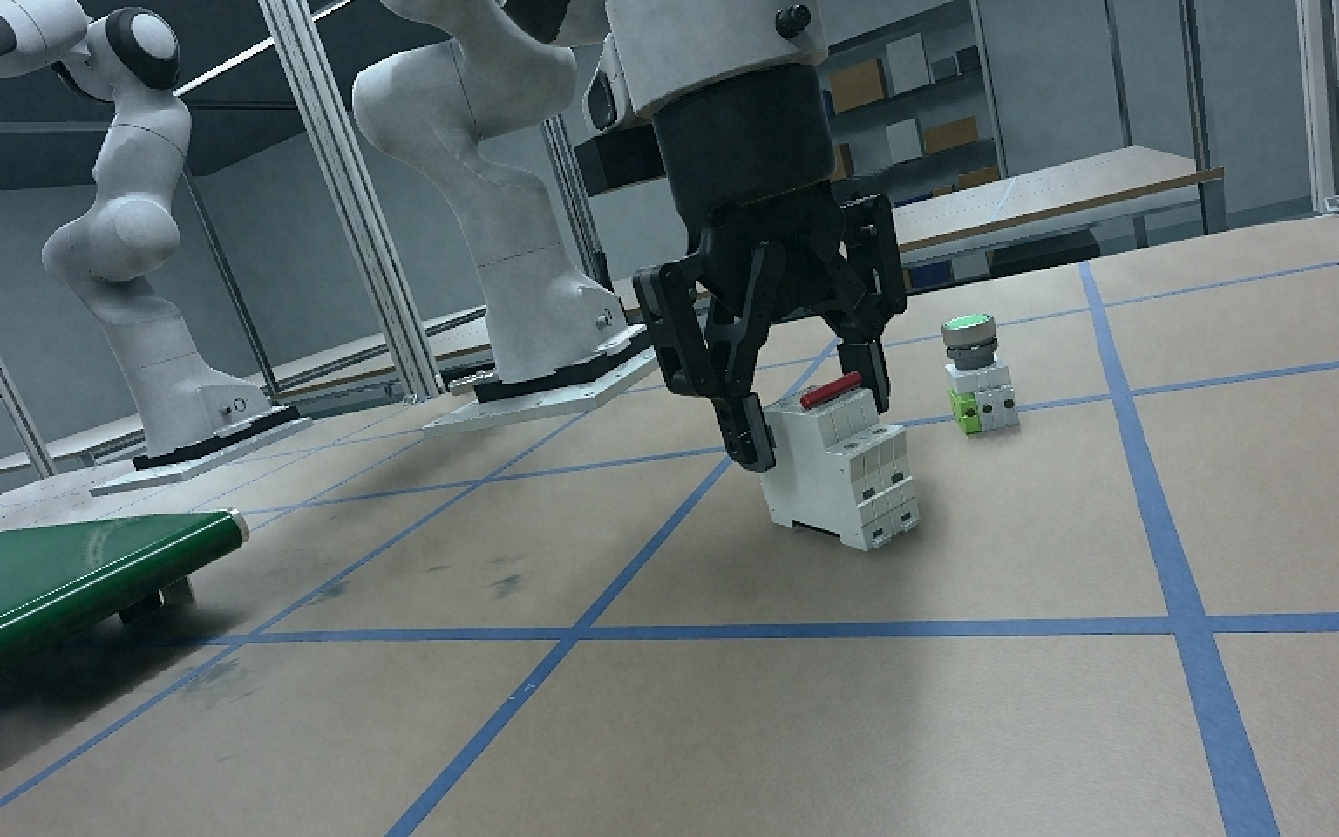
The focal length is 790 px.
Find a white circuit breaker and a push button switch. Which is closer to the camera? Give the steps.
White circuit breaker: at (829, 490), depth ≈ 36.5 cm
Push button switch: at (973, 353), depth ≈ 45.1 cm
Compare the depths: 36.5 < 45.1
Answer: white circuit breaker
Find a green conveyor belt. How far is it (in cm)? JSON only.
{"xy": [122, 578], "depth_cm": 44.2}
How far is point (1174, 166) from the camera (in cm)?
150.2
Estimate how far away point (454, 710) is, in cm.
32.7
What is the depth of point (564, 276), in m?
0.929
